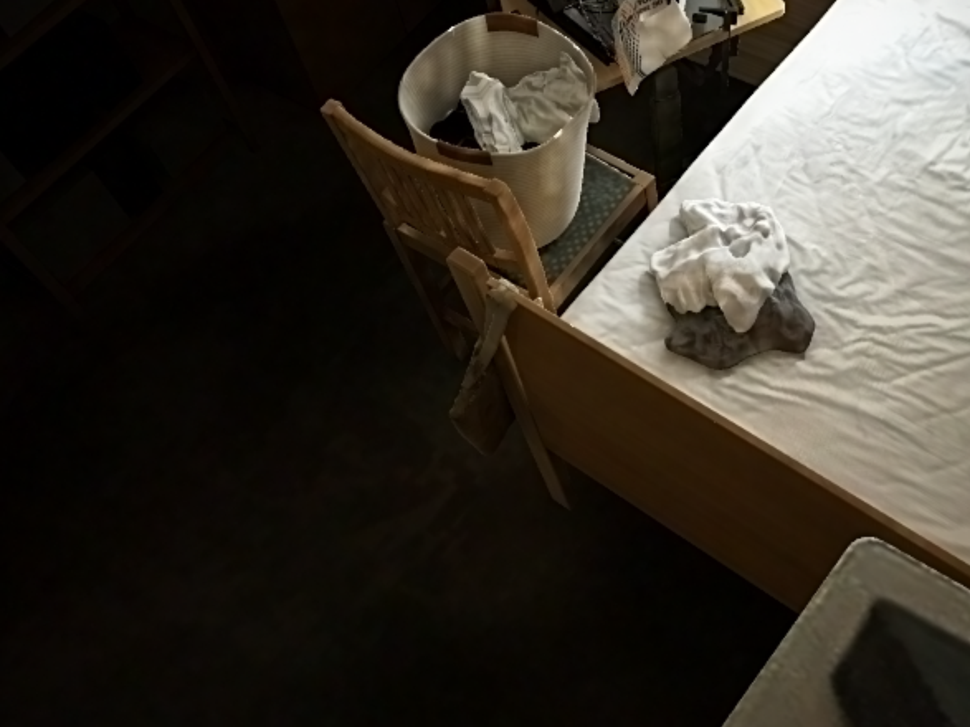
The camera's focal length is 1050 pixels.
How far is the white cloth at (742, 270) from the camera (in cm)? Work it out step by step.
True span ≈ 23.3 cm
Opposite edges: (686, 238), (774, 288)
Apparent span = √((774 − 686)² + (288 − 238)²) = 101 px
Depth = focal length × true span / apparent span = 1050 × 23.3 / 101 = 242.2 cm
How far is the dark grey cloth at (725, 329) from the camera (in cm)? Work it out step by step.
True span ≈ 31.2 cm
Opposite edges: (666, 345), (806, 309)
Apparent span = √((806 − 666)² + (345 − 309)²) = 145 px
Depth = focal length × true span / apparent span = 1050 × 31.2 / 145 = 225.9 cm
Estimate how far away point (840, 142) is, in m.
2.536
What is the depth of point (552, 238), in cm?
247.0
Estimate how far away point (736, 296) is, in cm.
224.0
